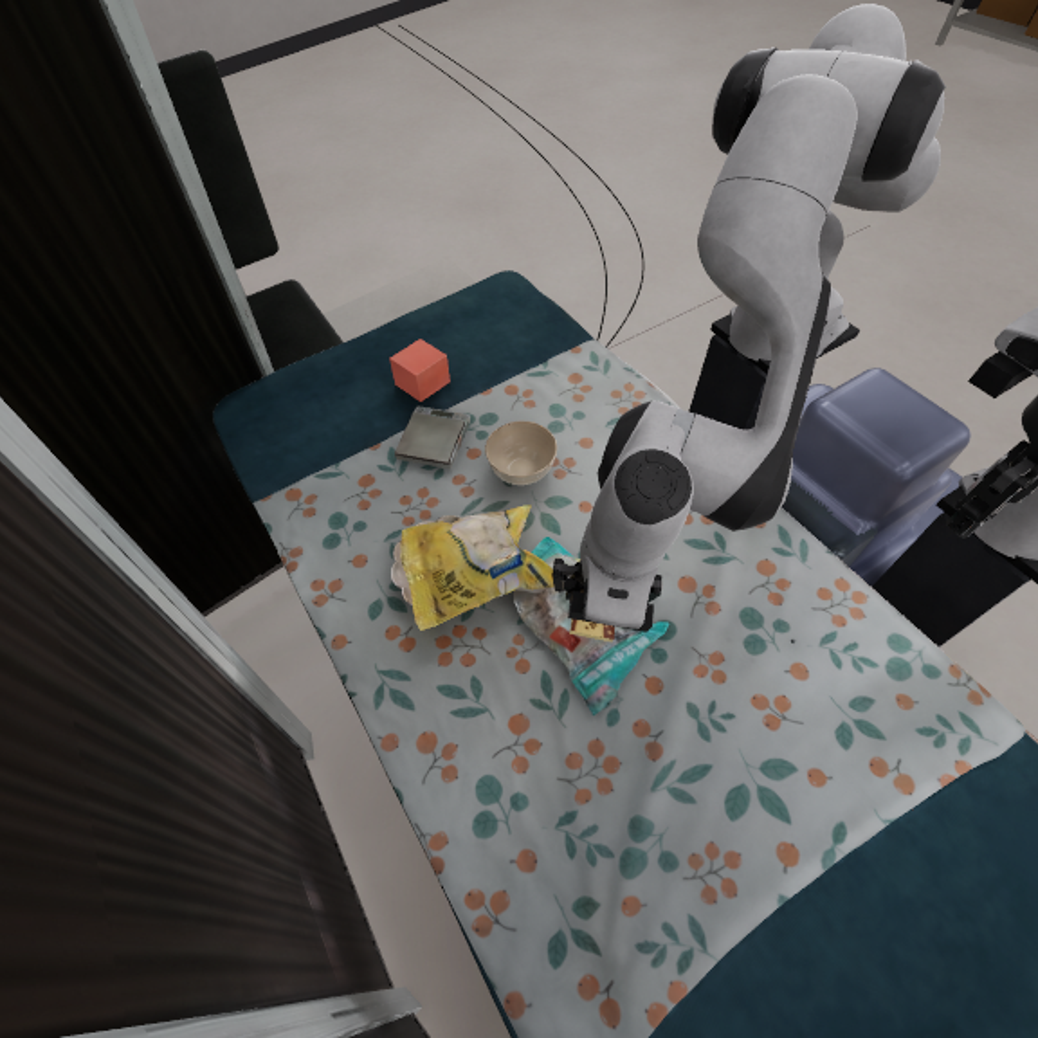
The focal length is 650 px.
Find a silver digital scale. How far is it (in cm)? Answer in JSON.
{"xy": [422, 431], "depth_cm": 114.5}
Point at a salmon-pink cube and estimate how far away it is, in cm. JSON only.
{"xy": [426, 377], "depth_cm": 117.8}
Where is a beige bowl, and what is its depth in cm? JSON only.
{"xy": [527, 449], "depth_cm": 111.4}
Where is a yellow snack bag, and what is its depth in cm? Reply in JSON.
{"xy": [483, 561], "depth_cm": 93.5}
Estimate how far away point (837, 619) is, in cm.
91.5
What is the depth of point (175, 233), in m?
1.040
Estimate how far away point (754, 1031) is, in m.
0.673
